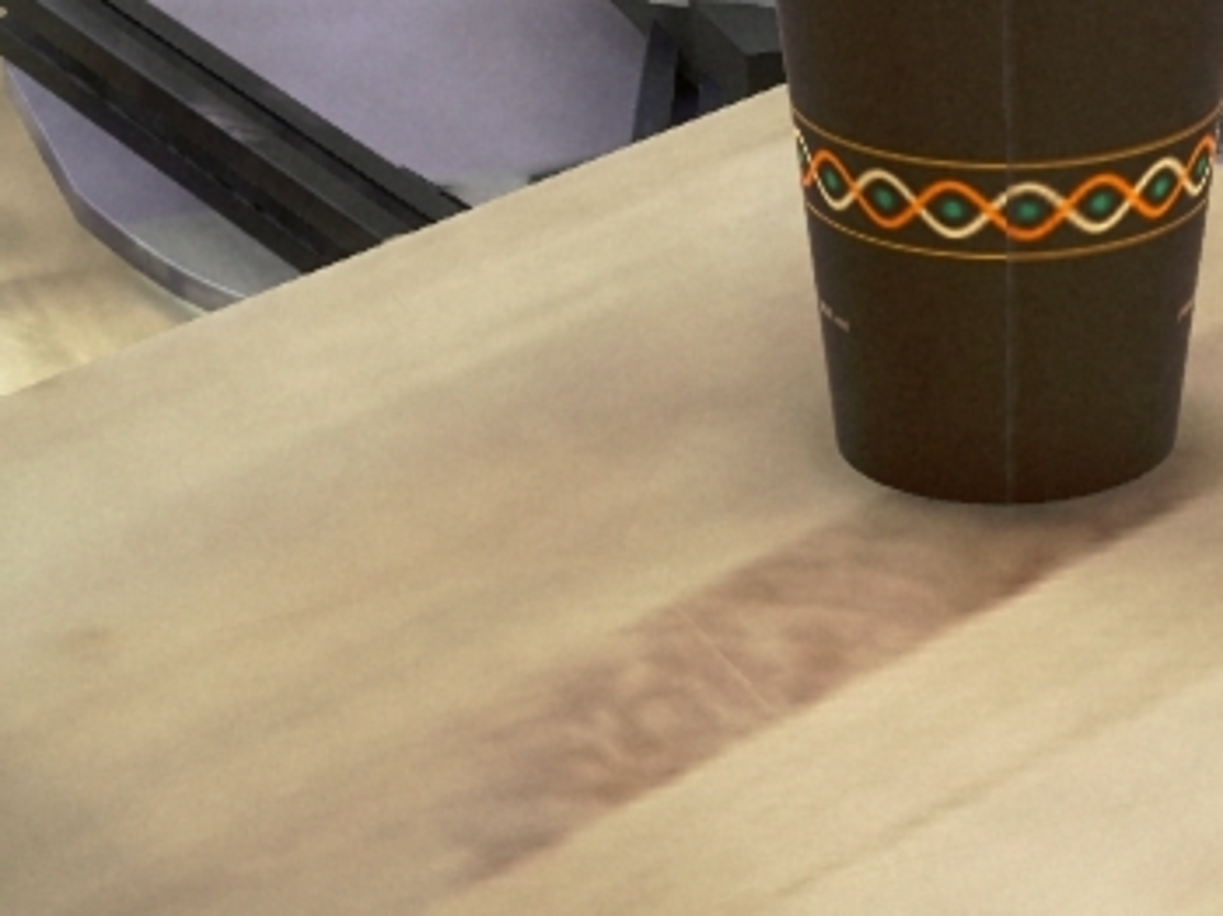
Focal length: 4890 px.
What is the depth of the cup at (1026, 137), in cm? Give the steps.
Actual size ≈ 7.3 cm
Edge pixels: (800, 177), (1222, 104)
Size in pixels = √((1222 − 800)² + (177 − 104)²) = 428 px
Distance = focal length × actual size ÷ size in pixels = 4890 × 7.3 ÷ 428 = 83.4 cm
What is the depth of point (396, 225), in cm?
114.5
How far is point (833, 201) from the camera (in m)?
0.828
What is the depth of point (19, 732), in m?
0.762
